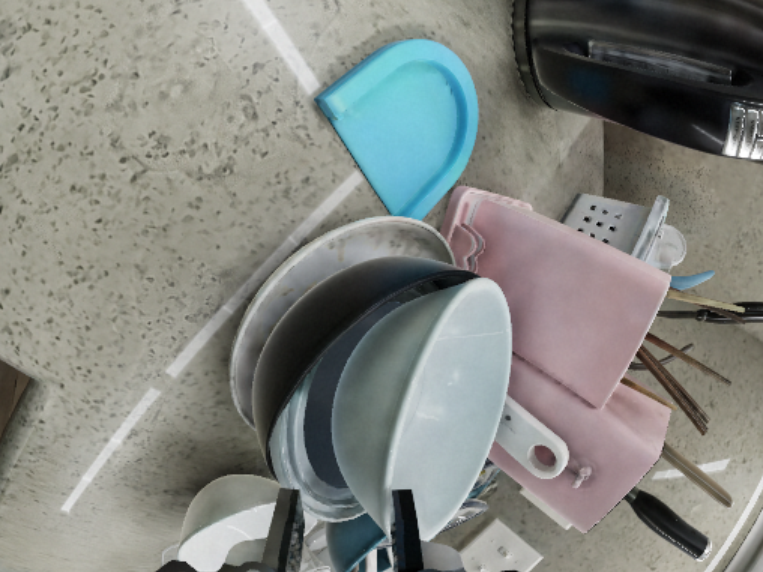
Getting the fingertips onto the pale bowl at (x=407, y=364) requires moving 2.2 centimetres right, 5.2 centimetres up and 2.2 centimetres forward.
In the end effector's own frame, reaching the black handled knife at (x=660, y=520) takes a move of 25.6 centimetres right, 13.3 centimetres down and 4.0 centimetres forward.
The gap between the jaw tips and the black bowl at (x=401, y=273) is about 10.2 centimetres.
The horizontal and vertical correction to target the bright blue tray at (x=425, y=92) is 4.6 centimetres right and 18.8 centimetres up.
